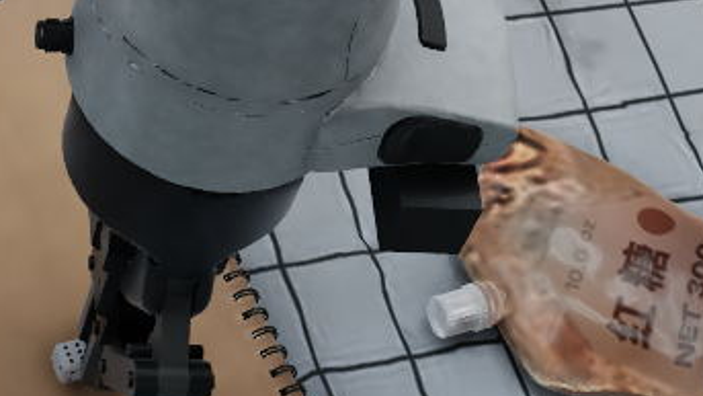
Could you figure out which of the brown spouted pouch at column 654, row 327 and pixel column 296, row 115 is farther away?
[1] the brown spouted pouch at column 654, row 327 [2] pixel column 296, row 115
=> 1
Tell me how much more distant pixel column 402, row 300 is than pixel column 160, row 349.
[1] 175 millimeters [2] 89 millimeters [3] 45 millimeters
=> 1
So how far away from us is pixel column 650, row 292 in this picture?
[1] 974 millimeters [2] 533 millimeters
=> 1
